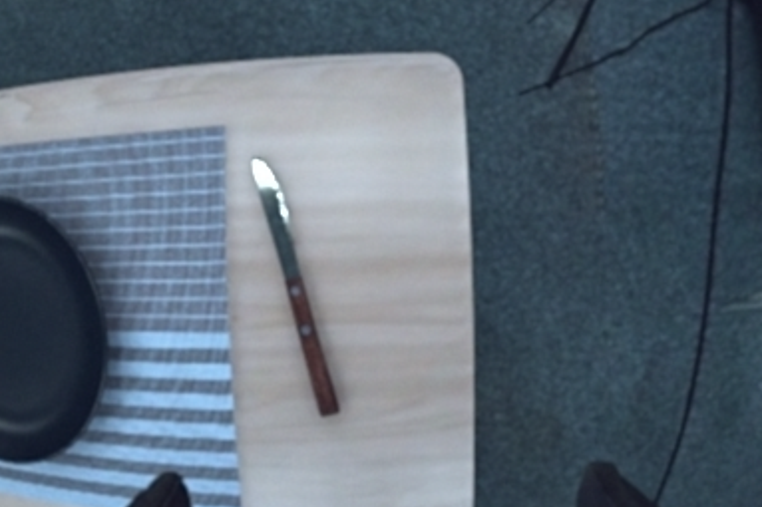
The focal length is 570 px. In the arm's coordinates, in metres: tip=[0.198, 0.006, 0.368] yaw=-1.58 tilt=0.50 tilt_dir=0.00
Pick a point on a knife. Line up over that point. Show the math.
Knife: at (273, 211)
Going straight down, the gripper lands at: (379, 316)
Gap right in the image ≈ -0.072 m
Gap up in the image ≈ 0.073 m
Image right, in the arm's axes = (cos(yaw), sin(yaw)) = (cos(-1.58), sin(-1.58)) = (-0.009, -1.000)
Image up, in the arm's axes = (-sin(yaw), cos(yaw)) = (1.000, -0.009)
Move = gap right · image right + gap up · image up = -0.072 · (-0.009, -1.000) + 0.073 · (1.000, -0.009) = (0.074, 0.071) m
Target = tip + move = (0.198, 0.006) + (0.074, 0.071) = (0.272, 0.077) m
Distance to move = √(0.074² + 0.071²) = 0.103 m
Lined up before the move (within 0.02 m)? 0.103 ≥ 0.02, so no
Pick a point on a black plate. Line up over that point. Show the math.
Black plate: at (0, 263)
Going straight down, the gripper lands at: (379, 316)
Gap right in the image ≈ -0.295 m
Gap up in the image ≈ 0.038 m
Image right, in the arm's axes = (cos(yaw), sin(yaw)) = (cos(-1.58), sin(-1.58)) = (-0.009, -1.000)
Image up, in the arm's axes = (-sin(yaw), cos(yaw)) = (1.000, -0.009)
Move = gap right · image right + gap up · image up = -0.295 · (-0.009, -1.000) + 0.038 · (1.000, -0.009) = (0.041, 0.295) m
Target = tip + move = (0.198, 0.006) + (0.041, 0.295) = (0.239, 0.301) m
Distance to move = √(0.041² + 0.295²) = 0.298 m
Lined up before the move (within 0.02 m)? 0.298 ≥ 0.02, so no
